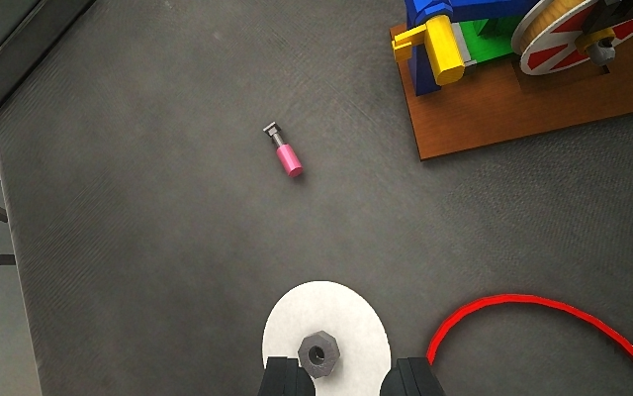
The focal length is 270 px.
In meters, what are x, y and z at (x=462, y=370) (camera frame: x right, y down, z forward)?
(0.098, 0.116, 0.185)

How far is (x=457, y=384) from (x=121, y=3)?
640 millimetres

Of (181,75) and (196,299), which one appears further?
(181,75)

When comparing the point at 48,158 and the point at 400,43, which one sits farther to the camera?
the point at 48,158

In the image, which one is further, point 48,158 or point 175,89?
point 48,158

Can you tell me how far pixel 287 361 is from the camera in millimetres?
98

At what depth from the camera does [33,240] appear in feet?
1.21

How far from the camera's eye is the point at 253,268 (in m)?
0.25

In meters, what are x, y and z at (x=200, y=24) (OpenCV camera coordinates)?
(-0.152, -0.226, 0.358)

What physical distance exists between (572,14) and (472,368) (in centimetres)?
21.8

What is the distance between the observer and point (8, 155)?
438 mm

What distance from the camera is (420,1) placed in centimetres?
16.2

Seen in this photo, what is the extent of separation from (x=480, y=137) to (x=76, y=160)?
0.48m

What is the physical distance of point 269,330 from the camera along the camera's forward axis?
0.23 meters

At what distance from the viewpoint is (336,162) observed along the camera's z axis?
25.0 cm

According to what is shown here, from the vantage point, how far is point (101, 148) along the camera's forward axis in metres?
0.37

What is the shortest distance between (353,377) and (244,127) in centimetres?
25.0
